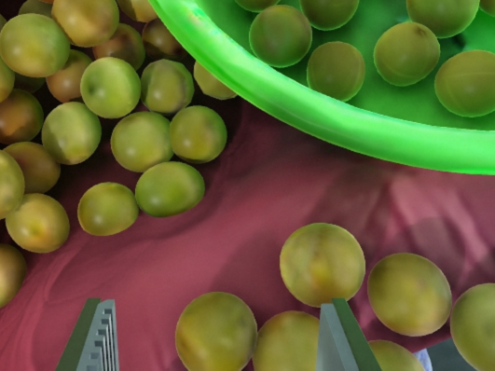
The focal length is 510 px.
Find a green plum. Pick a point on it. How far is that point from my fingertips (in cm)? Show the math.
Where the fingertips would meet: pixel (215, 337), depth ≈ 13.8 cm
Green plum: pixel (288, 37), depth ≈ 25.1 cm
Forward = object depth - fingertip depth = 25.1 - 13.8 = 11.3 cm
Right of the fingertips ≈ 3.8 cm
Down from the fingertips ≈ -10.5 cm
Total distance = √(forward² + right² + down²) = √(11.3² + 3.8² + (-10.5)²) = 15.9 cm
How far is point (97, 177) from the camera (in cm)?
29.9
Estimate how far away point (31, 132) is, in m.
0.29
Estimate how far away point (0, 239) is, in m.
0.29
